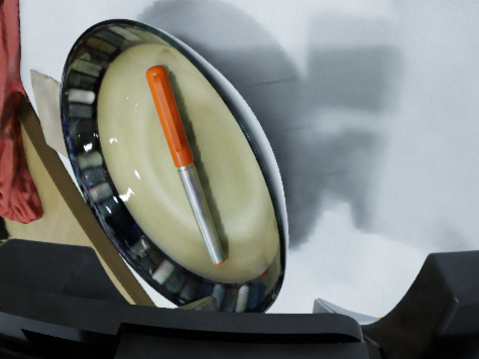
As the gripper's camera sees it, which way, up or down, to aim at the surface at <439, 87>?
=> up
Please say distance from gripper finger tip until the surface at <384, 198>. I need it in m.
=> 0.084
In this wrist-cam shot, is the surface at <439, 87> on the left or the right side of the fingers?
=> right
